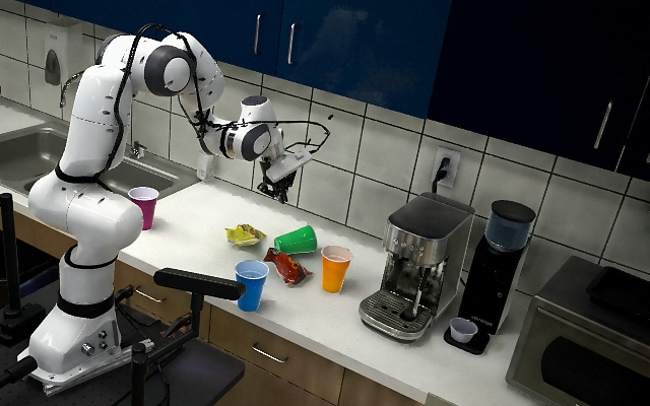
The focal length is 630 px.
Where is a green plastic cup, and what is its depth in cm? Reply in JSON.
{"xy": [293, 243], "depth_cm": 195.1}
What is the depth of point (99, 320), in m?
1.363
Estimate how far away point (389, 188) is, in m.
2.086
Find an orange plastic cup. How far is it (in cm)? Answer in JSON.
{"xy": [337, 269], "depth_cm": 177.4}
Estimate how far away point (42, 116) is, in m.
2.773
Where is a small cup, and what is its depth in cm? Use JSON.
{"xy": [466, 331], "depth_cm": 170.7}
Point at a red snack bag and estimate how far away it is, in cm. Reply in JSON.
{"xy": [278, 259], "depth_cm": 181.5}
